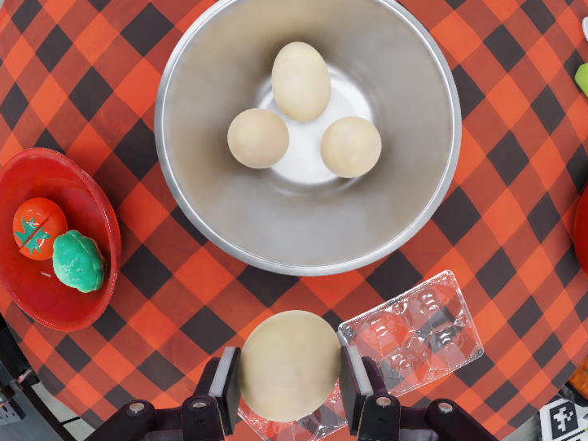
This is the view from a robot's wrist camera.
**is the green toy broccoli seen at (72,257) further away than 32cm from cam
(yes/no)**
No

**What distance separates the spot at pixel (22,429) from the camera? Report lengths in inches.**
12.5in

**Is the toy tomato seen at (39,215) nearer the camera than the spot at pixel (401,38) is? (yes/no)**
No

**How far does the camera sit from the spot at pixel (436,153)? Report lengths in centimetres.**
20.8cm

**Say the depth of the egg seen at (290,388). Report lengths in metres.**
0.111m

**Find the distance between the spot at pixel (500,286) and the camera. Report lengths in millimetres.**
292mm

